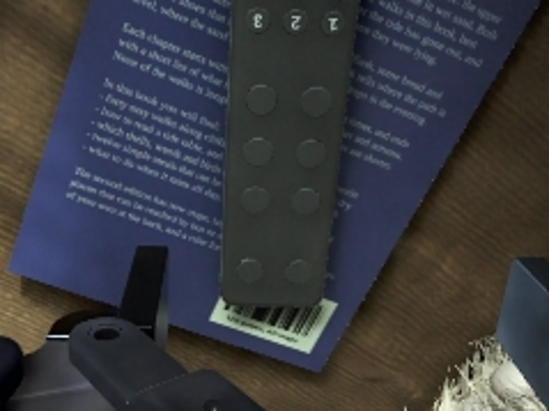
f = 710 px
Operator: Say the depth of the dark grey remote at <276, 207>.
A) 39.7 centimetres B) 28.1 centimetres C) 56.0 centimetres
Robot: B
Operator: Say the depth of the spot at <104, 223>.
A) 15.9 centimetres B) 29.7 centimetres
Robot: B
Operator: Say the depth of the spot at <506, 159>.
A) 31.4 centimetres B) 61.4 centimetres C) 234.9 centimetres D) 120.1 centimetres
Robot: A
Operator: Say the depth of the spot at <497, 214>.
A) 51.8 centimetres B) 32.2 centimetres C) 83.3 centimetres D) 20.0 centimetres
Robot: B
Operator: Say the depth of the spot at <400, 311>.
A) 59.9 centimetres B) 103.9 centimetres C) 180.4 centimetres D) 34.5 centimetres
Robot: D
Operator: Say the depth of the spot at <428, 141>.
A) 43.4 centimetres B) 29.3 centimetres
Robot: B
